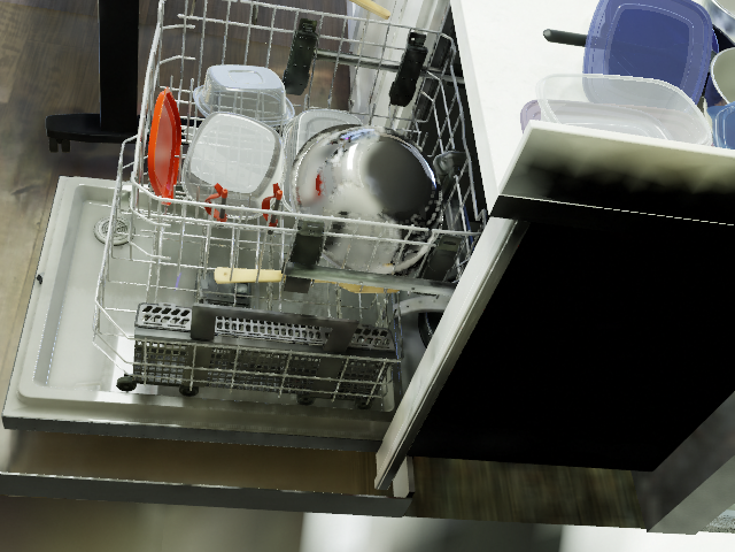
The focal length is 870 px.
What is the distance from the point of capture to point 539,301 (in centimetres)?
134.8

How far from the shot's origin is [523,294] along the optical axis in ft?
4.371

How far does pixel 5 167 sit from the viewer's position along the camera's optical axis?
2.122m

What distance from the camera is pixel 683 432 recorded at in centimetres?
169.8

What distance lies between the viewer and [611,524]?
186.0 cm

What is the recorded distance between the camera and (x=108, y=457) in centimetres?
170.7

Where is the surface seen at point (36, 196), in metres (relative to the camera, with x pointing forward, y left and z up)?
(2.087, 0.793, 0.191)

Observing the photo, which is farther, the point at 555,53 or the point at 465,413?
the point at 465,413

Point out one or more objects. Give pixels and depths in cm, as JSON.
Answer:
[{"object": "cutlery basket", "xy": [200, 328], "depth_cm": 143.3}, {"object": "dishwasher rack", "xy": [122, 384], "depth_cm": 158.0}]

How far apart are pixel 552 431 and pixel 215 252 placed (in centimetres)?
79.8

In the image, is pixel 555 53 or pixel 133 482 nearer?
pixel 555 53

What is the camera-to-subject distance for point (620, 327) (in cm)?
141.0

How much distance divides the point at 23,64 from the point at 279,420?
1350mm

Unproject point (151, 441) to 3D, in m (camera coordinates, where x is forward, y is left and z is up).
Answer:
(1.749, 0.434, -0.331)

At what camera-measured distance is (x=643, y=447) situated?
1.739 m

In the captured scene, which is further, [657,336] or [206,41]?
[206,41]

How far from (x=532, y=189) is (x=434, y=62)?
2.367 ft

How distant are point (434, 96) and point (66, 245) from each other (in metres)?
0.799
